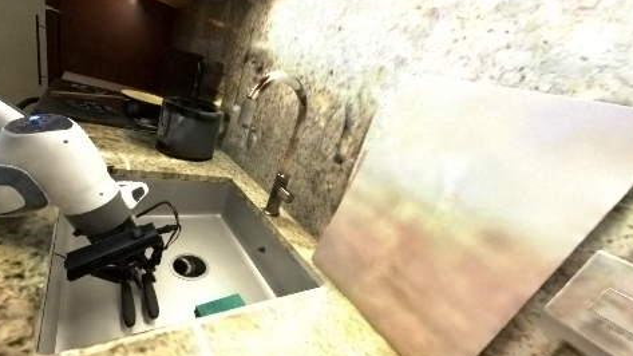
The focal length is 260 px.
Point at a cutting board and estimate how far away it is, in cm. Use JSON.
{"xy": [396, 249], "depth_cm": 45.0}
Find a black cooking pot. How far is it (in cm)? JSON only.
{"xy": [186, 135], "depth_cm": 87.5}
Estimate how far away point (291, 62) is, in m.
0.777
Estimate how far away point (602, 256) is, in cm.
29.8
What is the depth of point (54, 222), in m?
0.450
